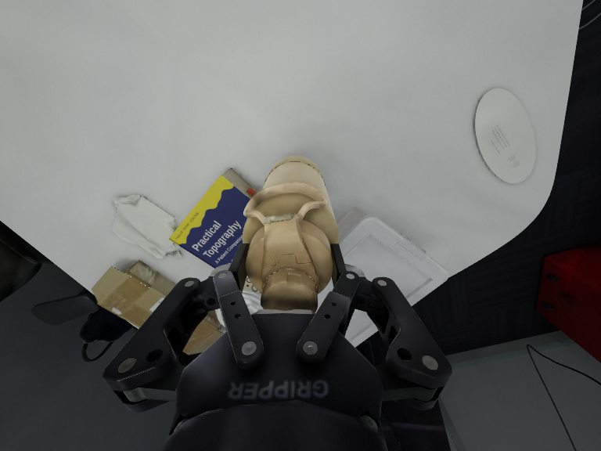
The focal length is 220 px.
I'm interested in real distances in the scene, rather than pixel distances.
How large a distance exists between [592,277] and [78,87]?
2.188 metres

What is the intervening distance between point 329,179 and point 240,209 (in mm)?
180

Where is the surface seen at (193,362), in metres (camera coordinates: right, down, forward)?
(-0.045, 0.058, 0.092)

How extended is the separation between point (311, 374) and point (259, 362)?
2.2 cm

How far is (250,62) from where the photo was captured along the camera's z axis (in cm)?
33.8

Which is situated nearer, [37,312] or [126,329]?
[37,312]

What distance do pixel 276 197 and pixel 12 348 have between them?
68.63 inches

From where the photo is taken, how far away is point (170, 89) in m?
0.356

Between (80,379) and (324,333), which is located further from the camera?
(80,379)

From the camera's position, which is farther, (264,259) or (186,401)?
(264,259)

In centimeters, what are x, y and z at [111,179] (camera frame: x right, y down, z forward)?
(-37.1, -9.0, 42.7)

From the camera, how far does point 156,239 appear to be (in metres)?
0.476

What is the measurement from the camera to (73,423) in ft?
3.768

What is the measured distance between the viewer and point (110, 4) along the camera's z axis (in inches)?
12.12

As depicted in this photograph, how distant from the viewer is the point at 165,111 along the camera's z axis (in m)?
0.371

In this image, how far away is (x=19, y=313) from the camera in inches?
43.97

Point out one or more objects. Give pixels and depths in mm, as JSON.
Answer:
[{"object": "white crumpled napkin", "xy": [147, 233], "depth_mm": 468}]

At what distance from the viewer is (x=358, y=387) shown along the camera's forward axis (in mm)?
83
